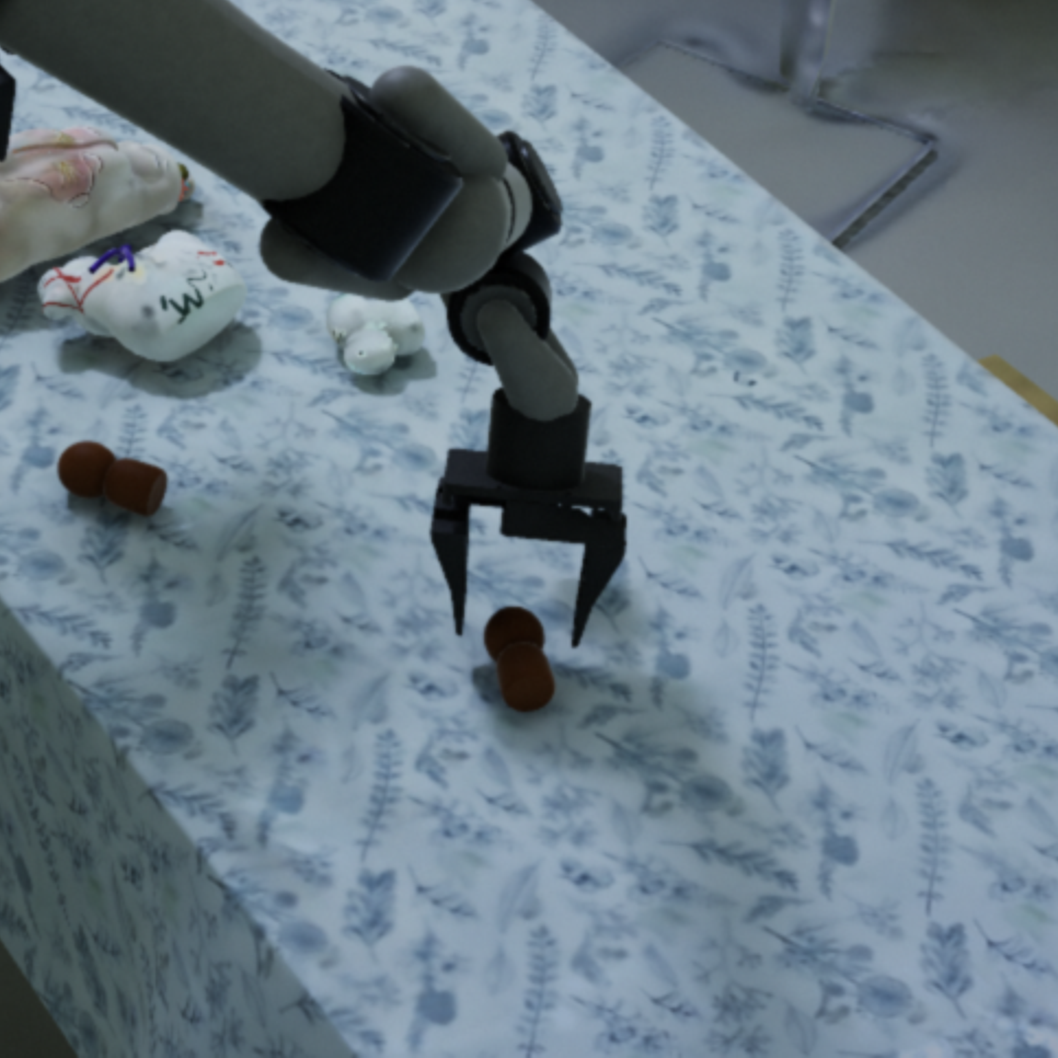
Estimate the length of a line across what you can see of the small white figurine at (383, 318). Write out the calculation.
Physical size ≈ 5.6 cm
Edges: (340, 345), (411, 302)
Apparent size = sqrt((411 - 340)^2 + (345 - 302)^2) = 83 px
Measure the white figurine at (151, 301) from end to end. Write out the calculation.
Physical size ≈ 11.0 cm
Edges: (79, 322), (240, 276)
Apparent size = sqrt((240 - 79)^2 + (322 - 276)^2) = 167 px
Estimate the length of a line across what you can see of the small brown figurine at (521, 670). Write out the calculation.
Physical size ≈ 6.5 cm
Edges: (506, 606), (532, 711)
Apparent size = sqrt((532 - 506)^2 + (711 - 606)^2) = 108 px
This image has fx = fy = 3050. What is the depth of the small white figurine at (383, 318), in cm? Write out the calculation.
Depth = focal length * physical size / apparent size = 3050 * 5.6 / 83 = 205.8 cm
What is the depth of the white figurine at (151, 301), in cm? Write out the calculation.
Depth = focal length * physical size / apparent size = 3050 * 11.0 / 167 = 200.9 cm
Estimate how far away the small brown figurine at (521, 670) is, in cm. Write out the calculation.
Depth = focal length * physical size / apparent size = 3050 * 6.5 / 108 = 183.6 cm
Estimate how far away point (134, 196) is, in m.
2.090
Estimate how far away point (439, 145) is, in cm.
142.6
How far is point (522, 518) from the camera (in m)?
1.721
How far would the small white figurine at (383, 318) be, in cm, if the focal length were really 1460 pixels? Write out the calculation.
Depth = focal length * physical size / apparent size = 1460 * 5.6 / 83 = 98.5 cm
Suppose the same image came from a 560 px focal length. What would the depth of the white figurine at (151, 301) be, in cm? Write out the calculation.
Depth = focal length * physical size / apparent size = 560 * 11.0 / 167 = 36.9 cm
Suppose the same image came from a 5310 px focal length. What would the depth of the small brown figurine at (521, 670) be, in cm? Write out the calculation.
Depth = focal length * physical size / apparent size = 5310 * 6.5 / 108 = 319.6 cm
